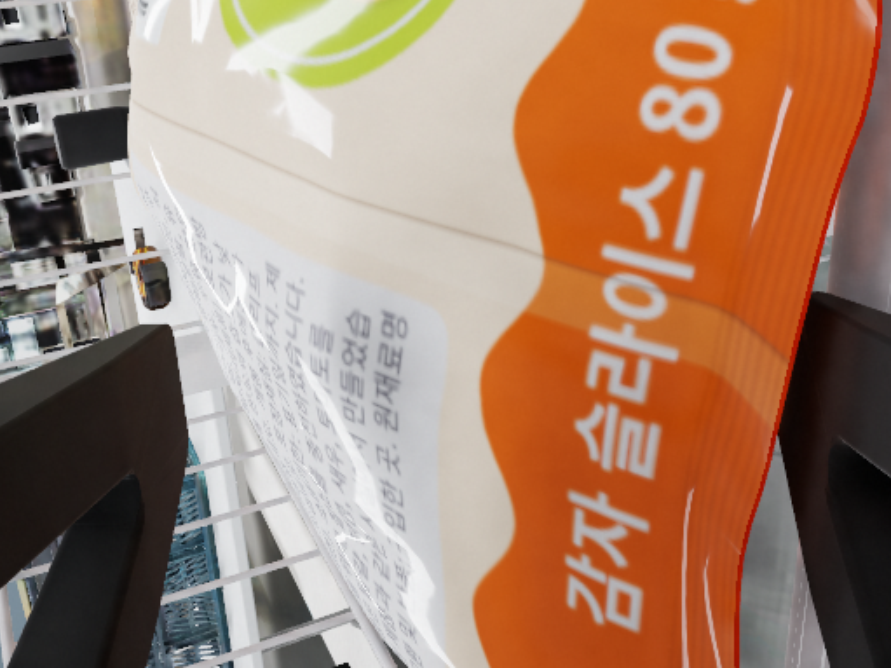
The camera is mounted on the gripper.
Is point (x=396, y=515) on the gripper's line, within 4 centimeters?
Yes.
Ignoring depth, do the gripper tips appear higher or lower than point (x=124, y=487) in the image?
Higher.
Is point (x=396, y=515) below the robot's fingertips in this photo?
Yes.
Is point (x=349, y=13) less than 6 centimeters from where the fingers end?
Yes.
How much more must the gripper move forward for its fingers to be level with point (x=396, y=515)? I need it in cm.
Approx. 1.1 centimeters.
